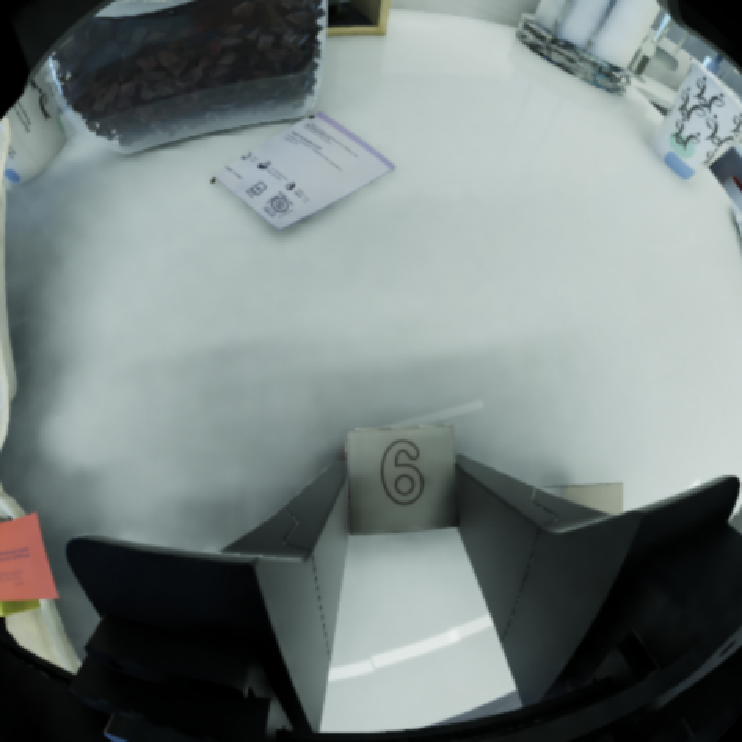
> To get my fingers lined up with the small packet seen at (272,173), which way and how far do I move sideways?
Maybe 5.2 centimeters to the left.
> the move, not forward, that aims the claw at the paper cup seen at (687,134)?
30.0 centimeters to the right and 22.5 centimeters up in the gripper's own frame.
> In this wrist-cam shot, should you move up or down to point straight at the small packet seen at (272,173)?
I'd say up.
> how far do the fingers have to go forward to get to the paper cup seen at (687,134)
Roughly 12.7 centimeters ahead of the tips.
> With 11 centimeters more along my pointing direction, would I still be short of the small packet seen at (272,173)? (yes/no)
no
